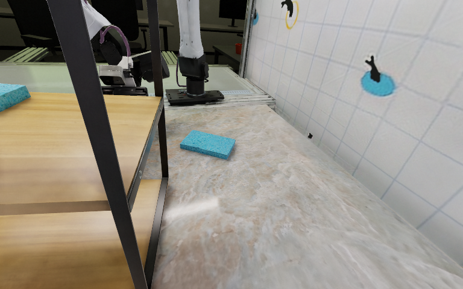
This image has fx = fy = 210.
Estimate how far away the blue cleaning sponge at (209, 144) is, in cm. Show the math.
Real span ≈ 12.3 cm
Edge pixels: (184, 138), (231, 149)
Span in pixels = sqrt((231 - 184)^2 + (149 - 138)^2) = 48 px
Depth = focal length * real span / span in pixels = 210 * 12.3 / 48 = 53.8 cm
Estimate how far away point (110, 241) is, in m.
0.293
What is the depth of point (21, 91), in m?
0.260
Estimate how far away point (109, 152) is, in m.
0.126
